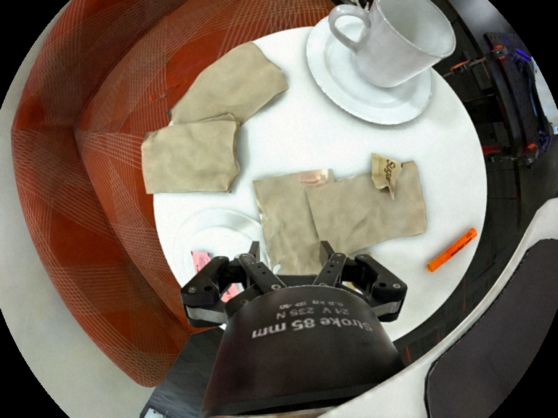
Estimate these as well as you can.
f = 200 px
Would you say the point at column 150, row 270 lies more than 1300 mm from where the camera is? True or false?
False.
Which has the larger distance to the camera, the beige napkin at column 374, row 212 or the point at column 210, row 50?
The point at column 210, row 50.
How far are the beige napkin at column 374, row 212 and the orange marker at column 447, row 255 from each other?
Approximately 168 mm.
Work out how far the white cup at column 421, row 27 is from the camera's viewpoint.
Approximately 125 mm.
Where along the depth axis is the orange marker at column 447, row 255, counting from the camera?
Approximately 253 mm.
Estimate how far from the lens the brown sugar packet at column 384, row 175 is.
Approximately 242 mm.
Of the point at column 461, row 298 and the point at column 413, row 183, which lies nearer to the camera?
The point at column 413, row 183.
